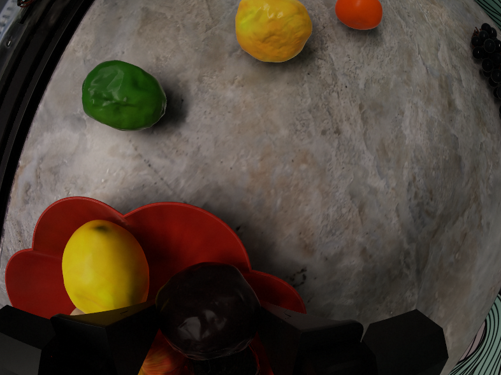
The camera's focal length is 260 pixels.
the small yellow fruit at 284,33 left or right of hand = right
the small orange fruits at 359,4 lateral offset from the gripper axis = right by 120mm
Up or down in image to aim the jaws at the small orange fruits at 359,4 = up
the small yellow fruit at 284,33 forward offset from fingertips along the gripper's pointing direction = 8mm
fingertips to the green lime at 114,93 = 150mm
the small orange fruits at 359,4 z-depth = 162mm
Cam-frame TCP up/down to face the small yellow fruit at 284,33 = up
